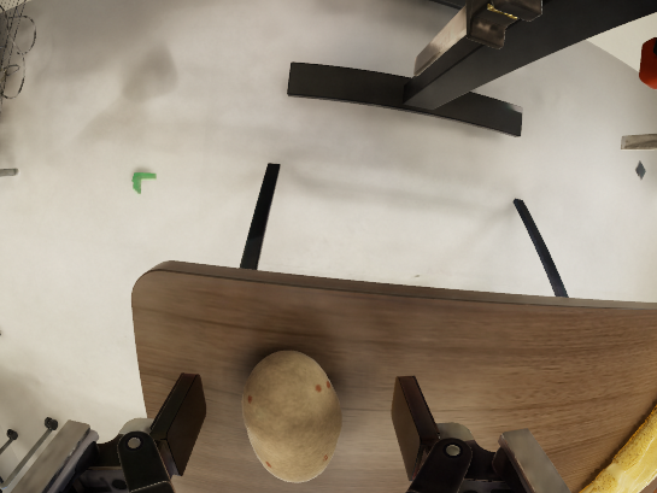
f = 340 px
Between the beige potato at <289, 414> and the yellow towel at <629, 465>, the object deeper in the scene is the yellow towel.
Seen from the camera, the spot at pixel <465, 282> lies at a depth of 89.9 cm.
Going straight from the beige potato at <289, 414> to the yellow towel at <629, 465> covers 30.9 cm.
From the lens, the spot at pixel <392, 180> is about 82.7 cm away.
